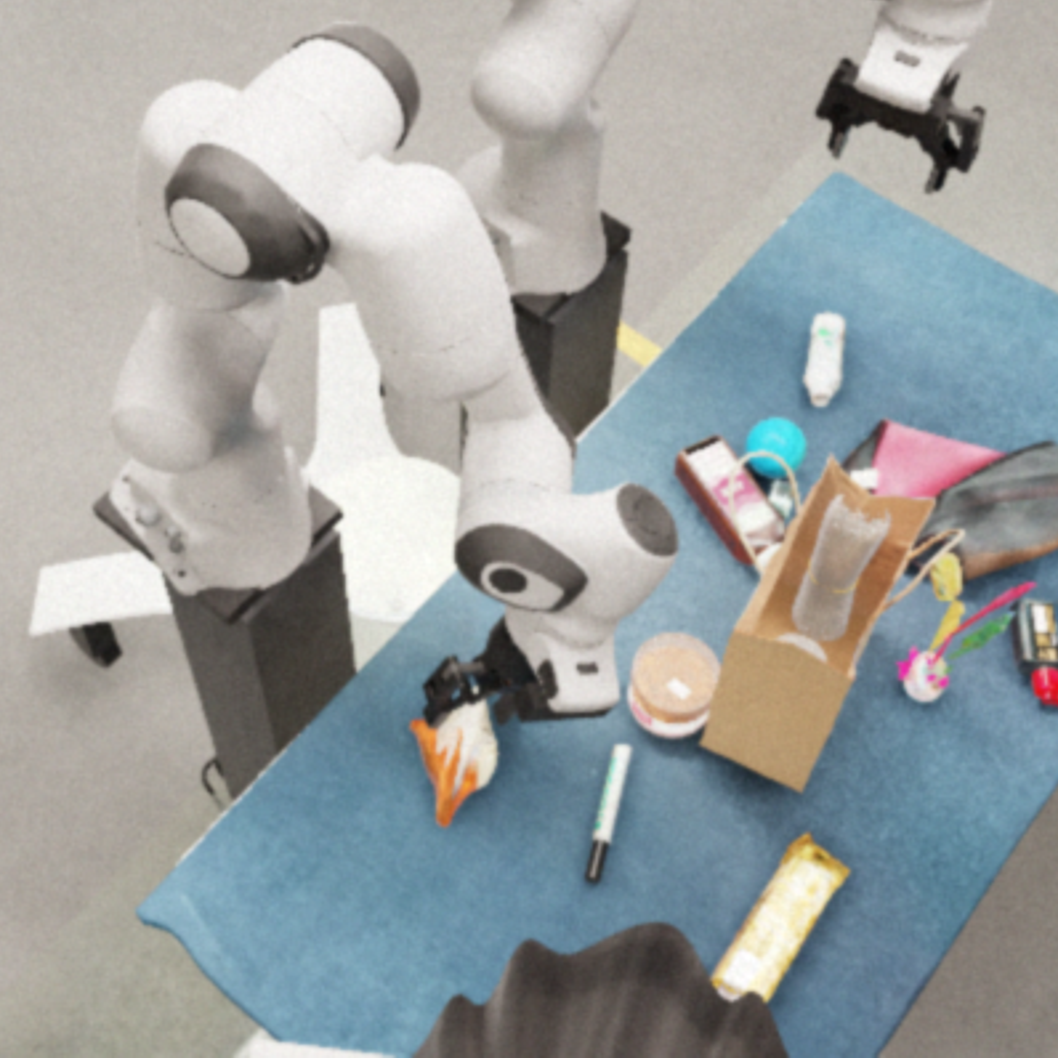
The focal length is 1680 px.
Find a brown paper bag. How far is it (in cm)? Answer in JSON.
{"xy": [766, 697], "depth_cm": 150.5}
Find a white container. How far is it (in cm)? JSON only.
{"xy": [828, 352], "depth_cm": 185.1}
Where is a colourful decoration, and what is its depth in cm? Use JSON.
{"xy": [921, 676], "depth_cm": 161.8}
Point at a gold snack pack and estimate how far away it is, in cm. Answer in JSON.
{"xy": [769, 939], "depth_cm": 148.6}
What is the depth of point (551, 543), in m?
1.36
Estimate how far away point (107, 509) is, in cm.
177.4
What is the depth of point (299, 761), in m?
1.63
